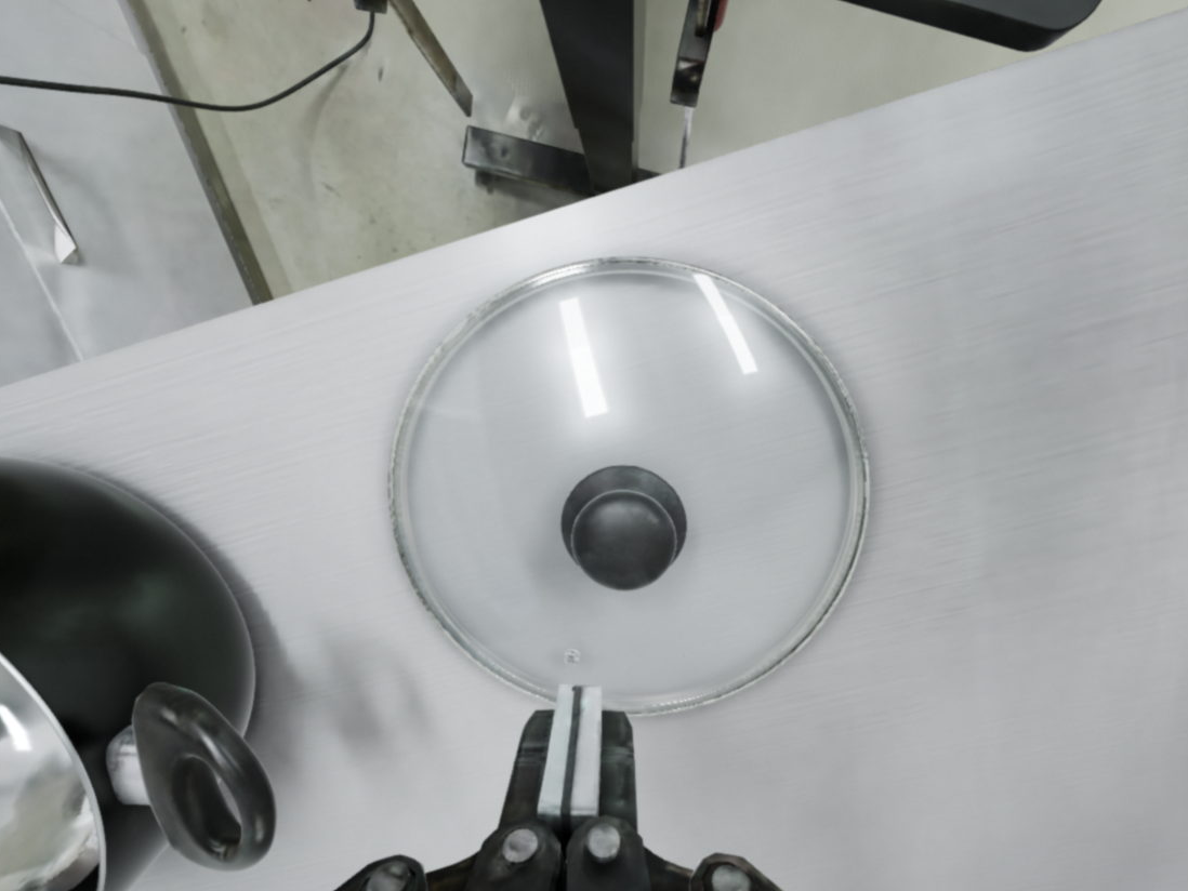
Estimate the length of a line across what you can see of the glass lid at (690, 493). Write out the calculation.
Real span ≈ 24.3 cm
Edges: (390, 449), (867, 520)
Span in the image = √((867 - 390)² + (520 - 449)²) = 482 px
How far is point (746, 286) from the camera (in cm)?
23.3
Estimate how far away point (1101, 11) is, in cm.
96.8
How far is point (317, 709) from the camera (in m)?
0.308
